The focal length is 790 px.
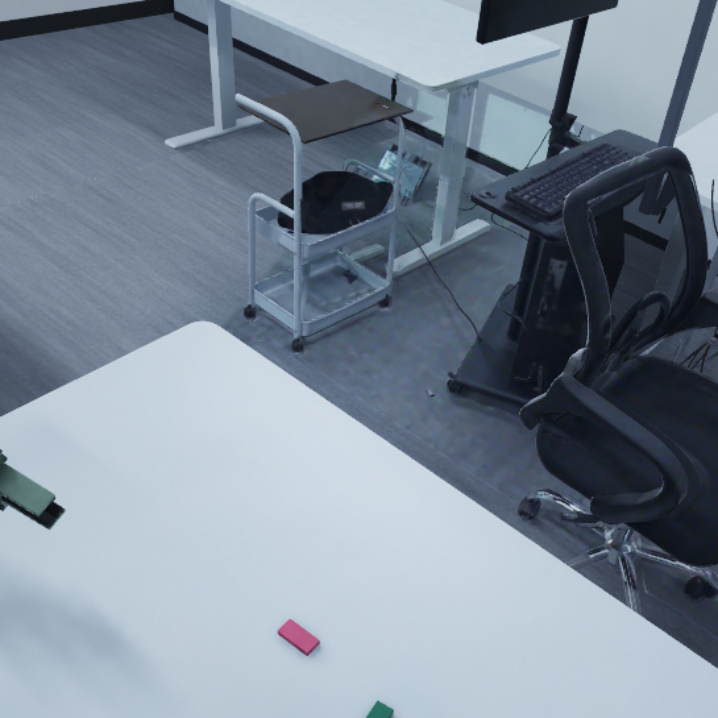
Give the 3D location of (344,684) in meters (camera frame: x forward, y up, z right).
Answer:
(0.816, -0.347, -0.014)

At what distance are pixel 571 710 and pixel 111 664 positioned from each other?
485mm

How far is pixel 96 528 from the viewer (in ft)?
3.173

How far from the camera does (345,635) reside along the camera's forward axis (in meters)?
0.863

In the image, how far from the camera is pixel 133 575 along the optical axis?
3.009 ft

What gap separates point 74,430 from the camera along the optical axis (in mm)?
1096

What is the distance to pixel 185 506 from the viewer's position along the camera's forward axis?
3.280ft

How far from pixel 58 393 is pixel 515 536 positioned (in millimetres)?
661

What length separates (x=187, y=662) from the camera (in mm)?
833

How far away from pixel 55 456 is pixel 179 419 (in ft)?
0.525

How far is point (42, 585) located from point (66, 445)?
0.220 metres

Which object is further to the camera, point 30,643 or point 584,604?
point 584,604

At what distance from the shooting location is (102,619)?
0.870m

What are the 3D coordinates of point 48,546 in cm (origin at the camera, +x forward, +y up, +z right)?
(94.5, -22.0, -35.4)

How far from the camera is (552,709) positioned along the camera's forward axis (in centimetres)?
79.8

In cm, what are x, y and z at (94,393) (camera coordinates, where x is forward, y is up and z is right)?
(115.5, -5.4, -36.5)

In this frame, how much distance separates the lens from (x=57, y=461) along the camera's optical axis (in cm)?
105.0

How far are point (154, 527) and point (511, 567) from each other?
437mm

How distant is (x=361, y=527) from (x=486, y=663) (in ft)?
0.771
